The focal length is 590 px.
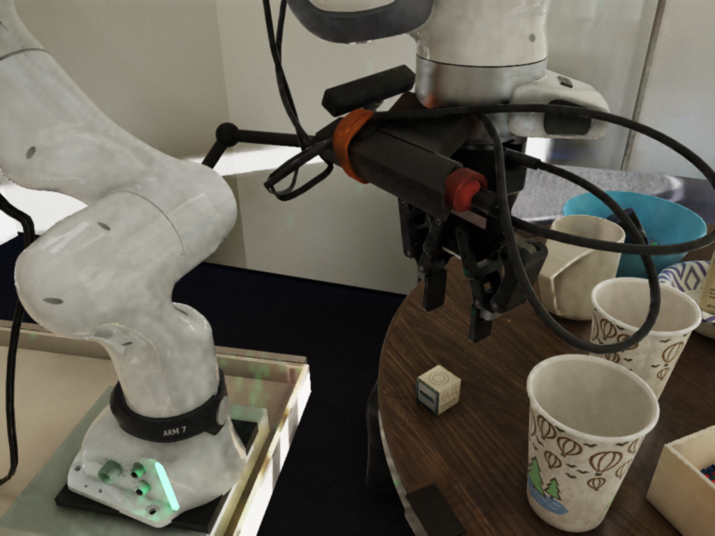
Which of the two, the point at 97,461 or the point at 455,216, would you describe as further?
the point at 97,461

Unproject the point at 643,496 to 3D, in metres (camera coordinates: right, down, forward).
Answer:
(0.232, 0.186, 0.478)

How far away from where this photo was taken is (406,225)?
509mm

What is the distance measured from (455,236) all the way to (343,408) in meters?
1.653

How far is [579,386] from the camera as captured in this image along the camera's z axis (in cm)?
46.4

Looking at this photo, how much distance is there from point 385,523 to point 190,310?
1205 mm

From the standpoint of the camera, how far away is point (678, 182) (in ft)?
6.042

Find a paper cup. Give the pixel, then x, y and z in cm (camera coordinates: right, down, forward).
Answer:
(581,471), at (15.5, 14.1, 40.7)

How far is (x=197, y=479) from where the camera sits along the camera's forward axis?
703 millimetres

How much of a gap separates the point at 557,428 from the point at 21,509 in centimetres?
67.0

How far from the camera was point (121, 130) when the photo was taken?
1.921ft

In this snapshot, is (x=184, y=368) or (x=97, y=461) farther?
(x=97, y=461)

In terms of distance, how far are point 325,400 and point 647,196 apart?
4.773 ft

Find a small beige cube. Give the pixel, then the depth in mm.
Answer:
(436, 387), 550 mm

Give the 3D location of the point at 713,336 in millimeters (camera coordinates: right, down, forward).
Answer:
(389, 75, 642)

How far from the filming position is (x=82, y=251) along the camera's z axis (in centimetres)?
49.9

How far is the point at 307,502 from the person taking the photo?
66.82 inches

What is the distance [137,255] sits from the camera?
530mm

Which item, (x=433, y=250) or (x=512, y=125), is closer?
(x=512, y=125)
